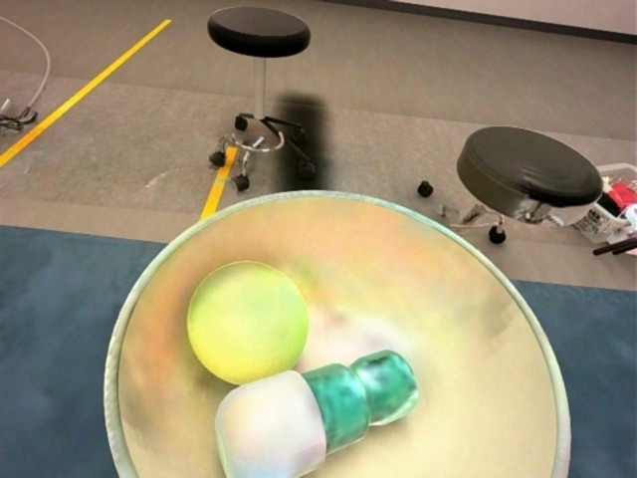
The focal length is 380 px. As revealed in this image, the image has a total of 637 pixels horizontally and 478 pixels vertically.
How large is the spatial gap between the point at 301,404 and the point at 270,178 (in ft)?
4.566

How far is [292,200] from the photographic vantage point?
0.136 m

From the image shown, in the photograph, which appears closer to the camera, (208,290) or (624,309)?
(208,290)

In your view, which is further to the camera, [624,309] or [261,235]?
[624,309]

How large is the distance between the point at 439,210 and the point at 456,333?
137.9cm

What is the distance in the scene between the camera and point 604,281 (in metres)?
1.275

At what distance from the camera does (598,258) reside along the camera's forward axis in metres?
1.355

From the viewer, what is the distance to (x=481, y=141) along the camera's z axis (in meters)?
0.857

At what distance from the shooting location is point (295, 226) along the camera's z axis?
0.469 ft

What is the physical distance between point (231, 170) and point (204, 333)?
141.4cm

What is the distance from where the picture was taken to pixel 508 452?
9.8cm

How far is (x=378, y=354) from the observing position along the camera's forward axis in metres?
0.128

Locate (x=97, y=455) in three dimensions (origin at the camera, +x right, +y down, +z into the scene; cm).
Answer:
(-6.9, 6.8, 11.7)

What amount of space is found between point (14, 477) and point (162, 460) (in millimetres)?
59

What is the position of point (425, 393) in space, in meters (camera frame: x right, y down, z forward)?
(0.038, 0.055, 0.134)

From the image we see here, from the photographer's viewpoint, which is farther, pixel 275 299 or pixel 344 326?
pixel 344 326

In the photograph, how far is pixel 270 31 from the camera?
44.43 inches
